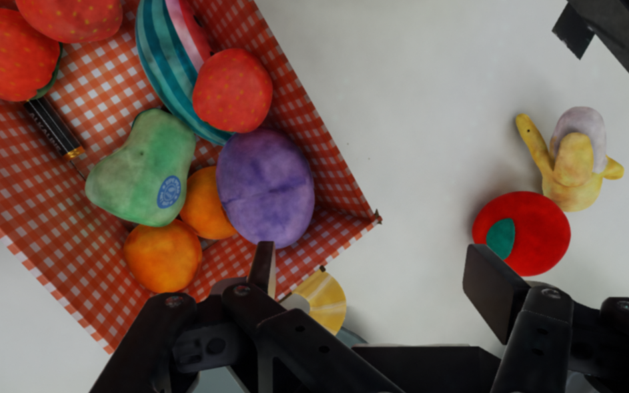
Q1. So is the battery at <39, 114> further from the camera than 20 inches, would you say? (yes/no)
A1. no

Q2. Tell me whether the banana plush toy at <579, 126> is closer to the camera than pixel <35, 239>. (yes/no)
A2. no

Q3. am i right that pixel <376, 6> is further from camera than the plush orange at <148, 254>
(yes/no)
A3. yes

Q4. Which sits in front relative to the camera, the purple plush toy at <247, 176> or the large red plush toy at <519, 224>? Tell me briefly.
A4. The purple plush toy, I think.

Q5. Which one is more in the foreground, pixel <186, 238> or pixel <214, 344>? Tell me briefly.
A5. Pixel <214, 344> is closer.

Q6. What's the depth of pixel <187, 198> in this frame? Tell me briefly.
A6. Roughly 11.3 inches.

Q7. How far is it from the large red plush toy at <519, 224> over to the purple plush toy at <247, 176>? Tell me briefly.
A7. Just about 9.9 inches.

